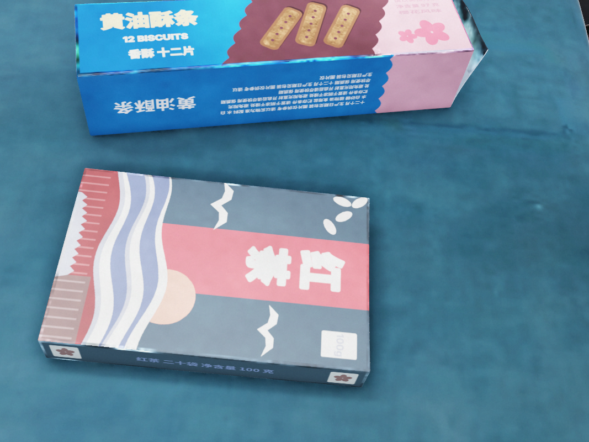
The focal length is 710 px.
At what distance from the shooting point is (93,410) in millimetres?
315

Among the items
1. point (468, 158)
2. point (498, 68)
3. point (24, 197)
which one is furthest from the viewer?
point (498, 68)

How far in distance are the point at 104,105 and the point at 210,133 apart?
0.203ft

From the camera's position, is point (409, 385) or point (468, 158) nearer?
point (409, 385)

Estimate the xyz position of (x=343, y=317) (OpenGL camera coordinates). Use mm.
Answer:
(23, -45, -330)

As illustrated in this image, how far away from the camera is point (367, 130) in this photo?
42.0 cm

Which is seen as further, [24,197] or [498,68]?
[498,68]

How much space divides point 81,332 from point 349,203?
0.14 metres

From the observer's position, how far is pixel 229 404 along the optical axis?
0.32 metres

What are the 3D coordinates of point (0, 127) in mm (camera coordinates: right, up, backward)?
(-163, 52, -393)

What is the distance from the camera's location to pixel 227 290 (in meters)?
0.33

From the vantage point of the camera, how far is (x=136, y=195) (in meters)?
0.35

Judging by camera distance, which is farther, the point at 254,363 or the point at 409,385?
the point at 409,385

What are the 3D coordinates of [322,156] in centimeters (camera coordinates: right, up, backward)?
(1.6, 3.7, -40.6)

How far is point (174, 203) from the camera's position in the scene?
35.4 cm

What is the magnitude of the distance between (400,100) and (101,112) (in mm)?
171

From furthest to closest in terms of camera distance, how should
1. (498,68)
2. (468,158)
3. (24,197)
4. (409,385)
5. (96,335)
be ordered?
(498,68) > (468,158) > (24,197) > (409,385) > (96,335)

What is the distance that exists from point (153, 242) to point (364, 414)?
0.13 metres

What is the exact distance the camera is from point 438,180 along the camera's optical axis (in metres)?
0.41

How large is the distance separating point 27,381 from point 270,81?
19.4 centimetres

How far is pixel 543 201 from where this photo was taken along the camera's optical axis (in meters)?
0.40

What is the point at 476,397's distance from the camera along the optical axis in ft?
1.11

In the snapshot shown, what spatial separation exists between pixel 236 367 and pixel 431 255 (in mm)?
123
